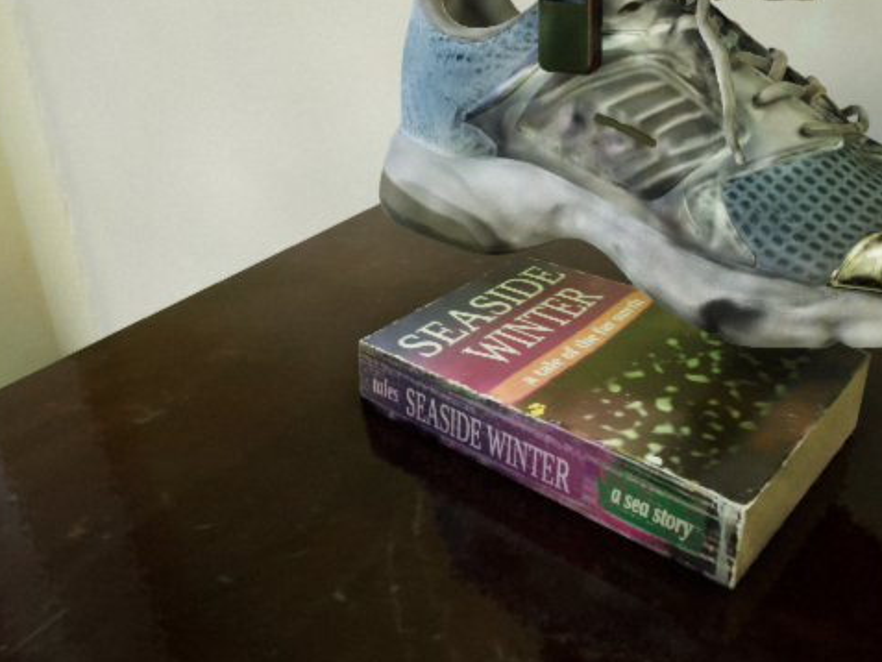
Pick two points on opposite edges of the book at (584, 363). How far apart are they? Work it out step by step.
True size: about 16.8 cm
Edge pixels: (445, 294), (816, 479)
Apparent size = sqrt((816 - 445)^2 + (479 - 294)^2) = 415 px
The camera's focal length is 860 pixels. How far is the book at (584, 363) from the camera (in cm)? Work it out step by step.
Depth = focal length * true size / apparent size = 860 * 16.8 / 415 = 34.8 cm
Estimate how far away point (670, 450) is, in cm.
28.0
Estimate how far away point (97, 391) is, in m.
0.38
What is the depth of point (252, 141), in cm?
105.5
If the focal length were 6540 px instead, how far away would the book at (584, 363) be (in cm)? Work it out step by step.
Depth = focal length * true size / apparent size = 6540 * 16.8 / 415 = 264.8 cm
